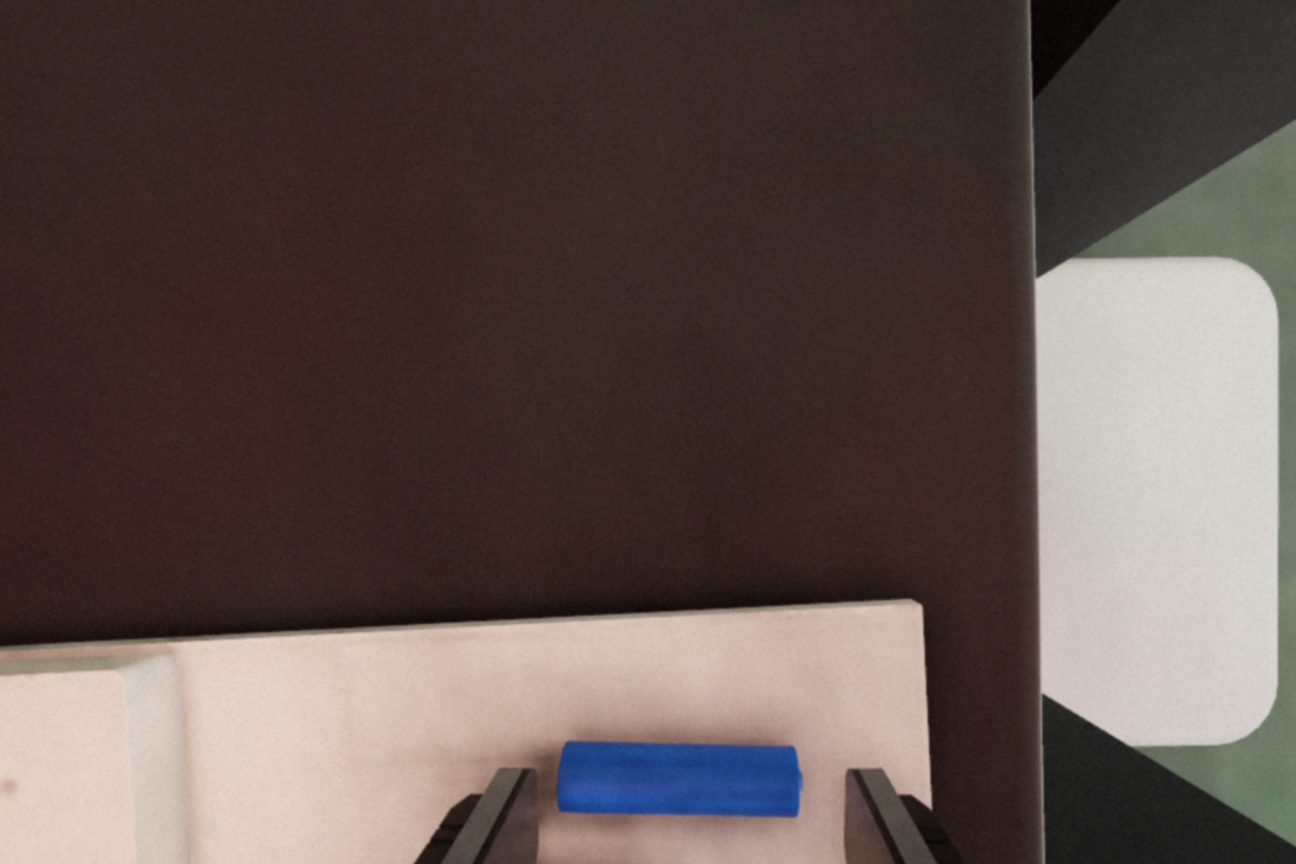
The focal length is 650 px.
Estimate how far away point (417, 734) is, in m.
0.145
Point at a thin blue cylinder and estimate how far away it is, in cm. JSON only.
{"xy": [767, 768], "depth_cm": 13.2}
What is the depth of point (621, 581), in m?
0.156
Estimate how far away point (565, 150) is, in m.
0.151
